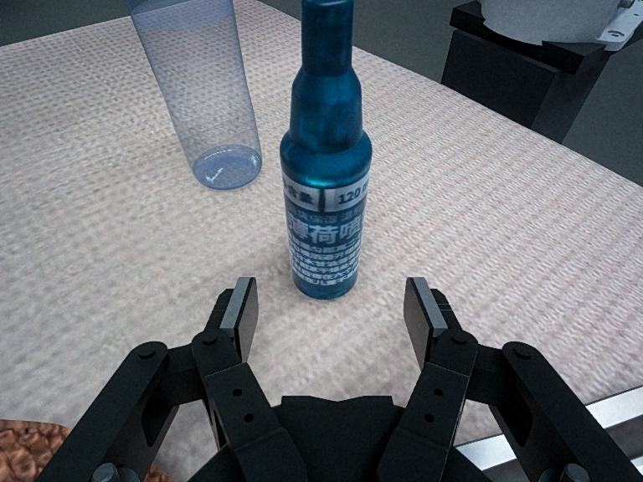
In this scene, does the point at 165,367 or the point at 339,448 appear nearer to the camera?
the point at 339,448

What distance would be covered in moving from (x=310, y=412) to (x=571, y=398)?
0.071m

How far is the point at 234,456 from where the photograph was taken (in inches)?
3.45

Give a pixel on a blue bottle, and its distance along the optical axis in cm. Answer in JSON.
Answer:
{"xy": [329, 210], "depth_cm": 16.9}

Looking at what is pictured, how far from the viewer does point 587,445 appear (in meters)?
0.093

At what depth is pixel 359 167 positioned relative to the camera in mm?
159

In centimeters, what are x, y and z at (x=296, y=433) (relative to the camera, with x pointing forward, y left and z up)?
(9.7, 0.6, -4.8)

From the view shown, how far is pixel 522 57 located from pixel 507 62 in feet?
0.054

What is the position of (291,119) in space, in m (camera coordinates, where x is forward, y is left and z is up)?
(0.153, 0.012, 0.048)

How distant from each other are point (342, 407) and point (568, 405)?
60 millimetres

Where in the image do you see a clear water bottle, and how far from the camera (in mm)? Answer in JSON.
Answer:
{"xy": [208, 62], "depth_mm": 212}

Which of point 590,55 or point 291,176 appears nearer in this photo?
point 291,176

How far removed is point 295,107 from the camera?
147mm

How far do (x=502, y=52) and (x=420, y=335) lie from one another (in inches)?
17.02

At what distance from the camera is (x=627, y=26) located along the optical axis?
1.433 feet

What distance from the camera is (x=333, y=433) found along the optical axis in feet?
0.320

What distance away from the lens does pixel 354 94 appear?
0.465 ft

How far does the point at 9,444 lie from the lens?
132 mm
